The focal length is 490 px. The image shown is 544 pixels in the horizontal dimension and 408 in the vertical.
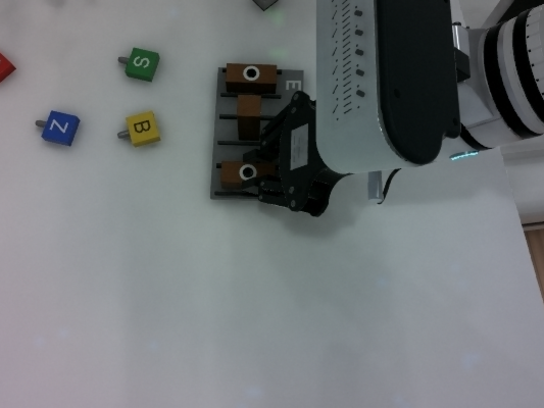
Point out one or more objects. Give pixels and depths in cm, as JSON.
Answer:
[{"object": "blue block", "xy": [68, 123], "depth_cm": 41.9}, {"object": "green block", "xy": [143, 66], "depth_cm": 43.6}, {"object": "red block", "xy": [1, 67], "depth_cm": 43.1}, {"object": "yellow block", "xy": [147, 134], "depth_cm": 41.9}]

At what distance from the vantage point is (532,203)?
0.89 metres

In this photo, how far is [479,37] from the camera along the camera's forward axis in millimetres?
235

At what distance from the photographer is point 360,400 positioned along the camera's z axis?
1.237ft

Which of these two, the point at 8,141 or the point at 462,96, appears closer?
the point at 462,96

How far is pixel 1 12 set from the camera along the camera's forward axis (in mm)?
458

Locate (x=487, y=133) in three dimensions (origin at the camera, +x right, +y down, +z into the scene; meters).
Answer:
(0.103, -0.034, 0.239)

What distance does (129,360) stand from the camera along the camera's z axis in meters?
0.38

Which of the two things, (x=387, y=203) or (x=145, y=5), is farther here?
(x=145, y=5)

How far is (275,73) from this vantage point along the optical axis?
0.42 meters

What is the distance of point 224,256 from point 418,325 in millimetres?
166

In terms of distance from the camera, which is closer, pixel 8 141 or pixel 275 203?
pixel 275 203

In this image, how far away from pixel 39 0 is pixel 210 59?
179 mm

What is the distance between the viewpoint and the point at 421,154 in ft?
0.56

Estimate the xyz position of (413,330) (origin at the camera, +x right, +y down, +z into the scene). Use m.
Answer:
(0.113, 0.101, 0.393)

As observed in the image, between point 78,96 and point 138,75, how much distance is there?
0.06m

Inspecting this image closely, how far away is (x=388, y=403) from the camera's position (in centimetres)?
37.7

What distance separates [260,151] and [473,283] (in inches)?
8.04
